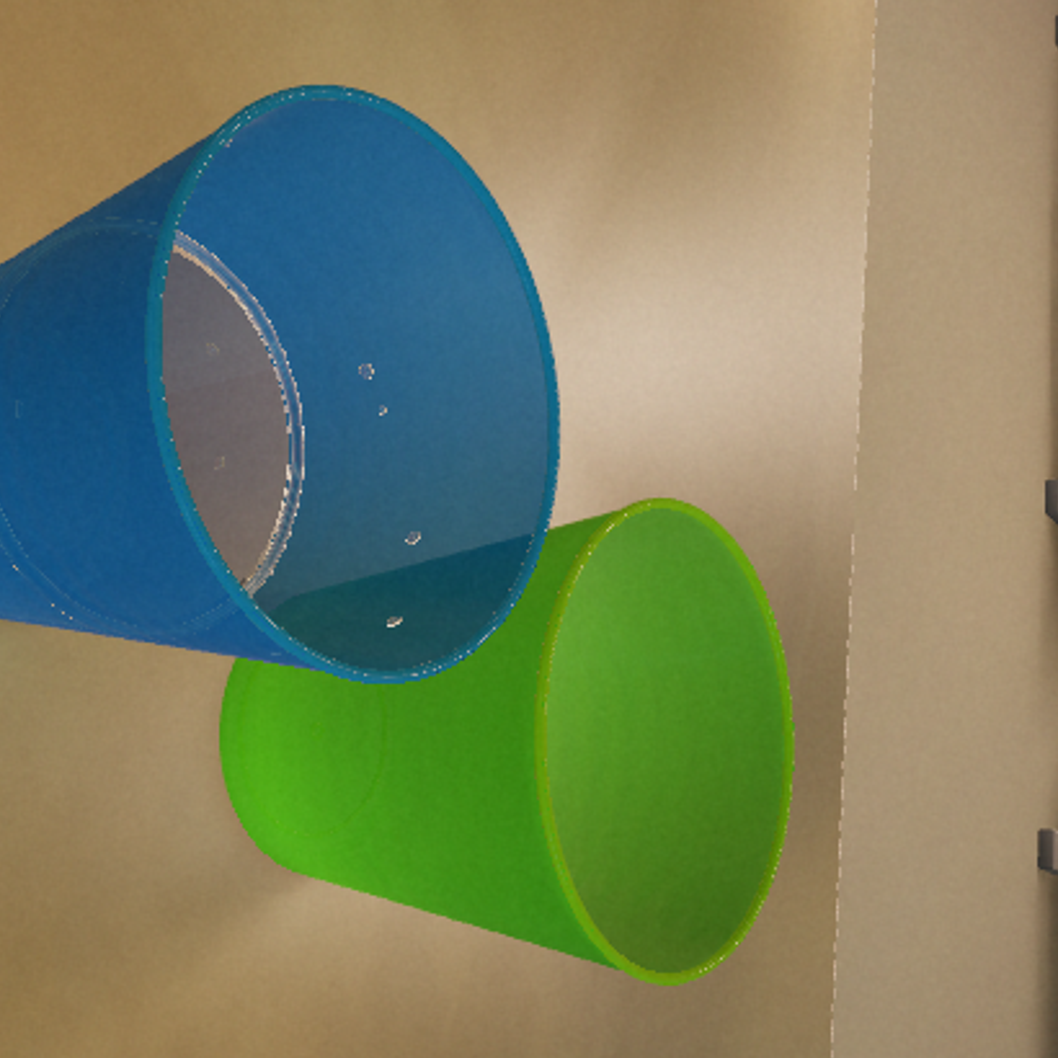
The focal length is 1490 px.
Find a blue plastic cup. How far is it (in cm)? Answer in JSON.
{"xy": [246, 416], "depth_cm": 23.2}
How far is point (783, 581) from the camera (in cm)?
43.7
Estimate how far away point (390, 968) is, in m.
0.297
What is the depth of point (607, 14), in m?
0.390
